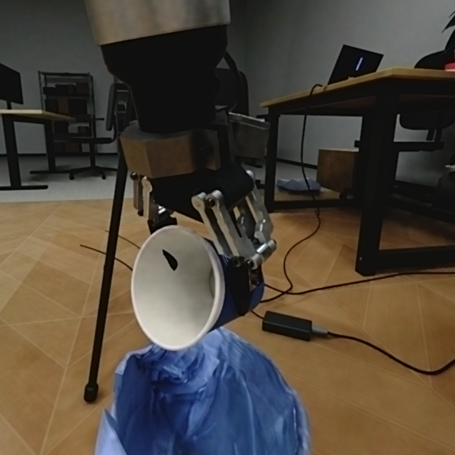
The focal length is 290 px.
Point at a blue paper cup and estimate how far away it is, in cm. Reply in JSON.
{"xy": [200, 297], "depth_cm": 28.4}
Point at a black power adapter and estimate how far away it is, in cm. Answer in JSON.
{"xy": [288, 321], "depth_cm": 80.4}
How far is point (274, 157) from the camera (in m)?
1.926
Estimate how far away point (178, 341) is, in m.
0.212
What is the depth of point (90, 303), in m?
0.939
